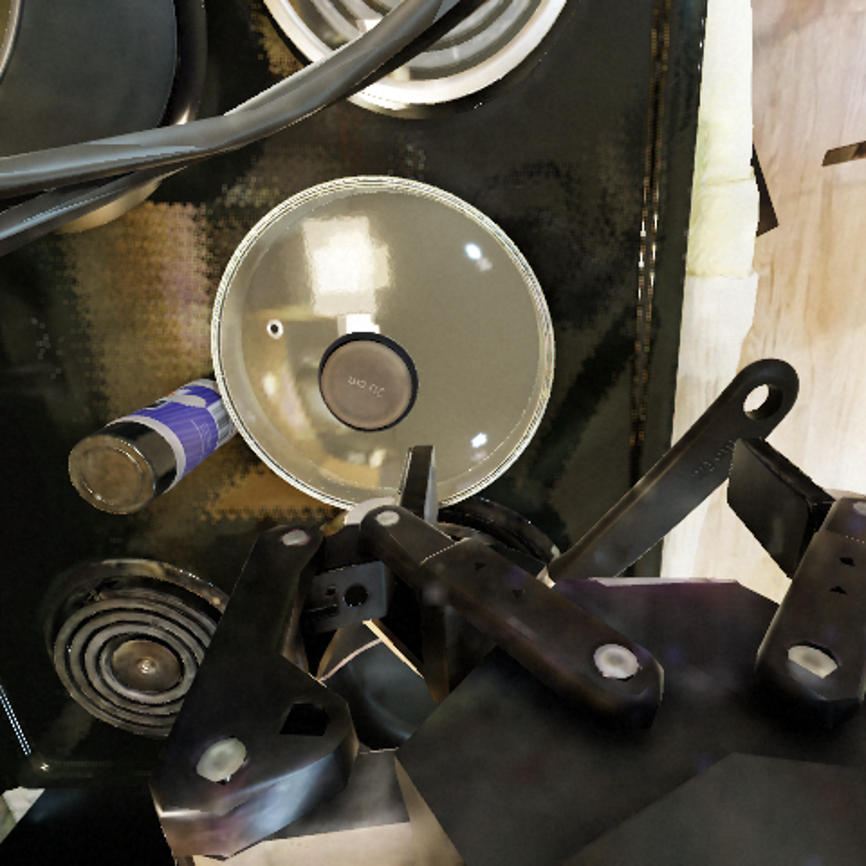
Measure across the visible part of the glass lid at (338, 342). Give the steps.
Real size ≈ 20.4 cm
Endpoints: (211, 345), (553, 338)
Size in pixels = sqrt((553 - 211)^2 + (345 - 338)^2) = 342 px
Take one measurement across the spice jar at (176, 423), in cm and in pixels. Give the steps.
Real size ≈ 4.2 cm
Endpoints: (157, 400), (205, 458)
Size in pixels = sqrt((205 - 157)^2 + (458 - 400)^2) = 75 px
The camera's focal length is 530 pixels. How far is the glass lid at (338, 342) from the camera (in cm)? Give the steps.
Depth = focal length * real size / size in pixels = 530 * 20.4 / 342 = 31.6 cm
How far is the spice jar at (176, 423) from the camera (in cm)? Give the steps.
Depth = focal length * real size / size in pixels = 530 * 4.2 / 75 = 29.7 cm
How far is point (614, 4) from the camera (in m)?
0.286
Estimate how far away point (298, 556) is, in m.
0.102
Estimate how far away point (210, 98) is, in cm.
30.4
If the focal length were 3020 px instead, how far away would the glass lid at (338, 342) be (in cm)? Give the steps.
Depth = focal length * real size / size in pixels = 3020 * 20.4 / 342 = 180.1 cm
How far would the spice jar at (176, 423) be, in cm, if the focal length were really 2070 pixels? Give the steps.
Depth = focal length * real size / size in pixels = 2070 * 4.2 / 75 = 115.9 cm
